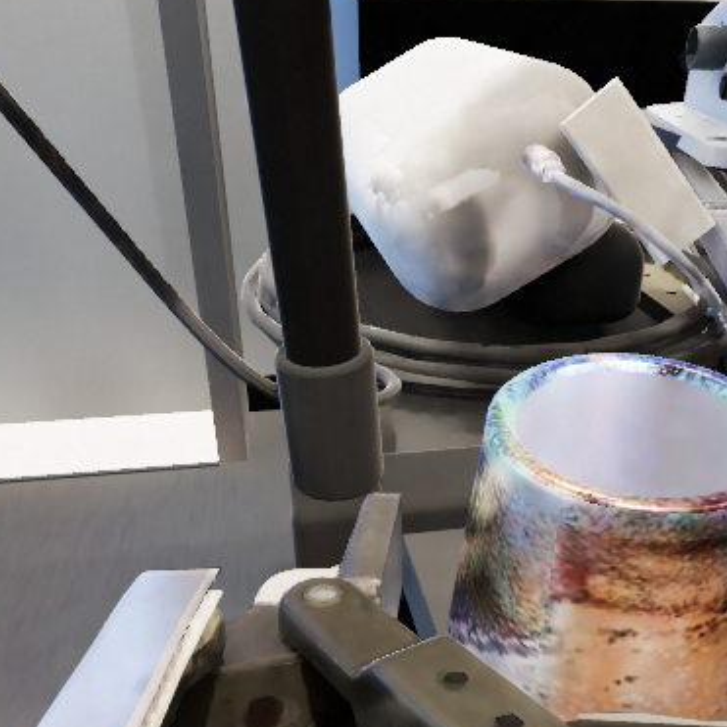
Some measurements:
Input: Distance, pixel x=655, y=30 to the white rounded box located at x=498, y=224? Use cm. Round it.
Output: 41 centimetres.
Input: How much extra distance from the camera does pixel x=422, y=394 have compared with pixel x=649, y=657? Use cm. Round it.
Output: 17 centimetres.
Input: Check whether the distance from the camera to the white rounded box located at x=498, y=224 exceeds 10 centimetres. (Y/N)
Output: Y.
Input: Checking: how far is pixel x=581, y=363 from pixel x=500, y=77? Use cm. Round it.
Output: 16 centimetres.
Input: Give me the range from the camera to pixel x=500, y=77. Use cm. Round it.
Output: 29 centimetres.
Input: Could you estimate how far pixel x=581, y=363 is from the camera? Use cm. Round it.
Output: 16 centimetres.
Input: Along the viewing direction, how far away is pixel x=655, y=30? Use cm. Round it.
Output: 61 centimetres.
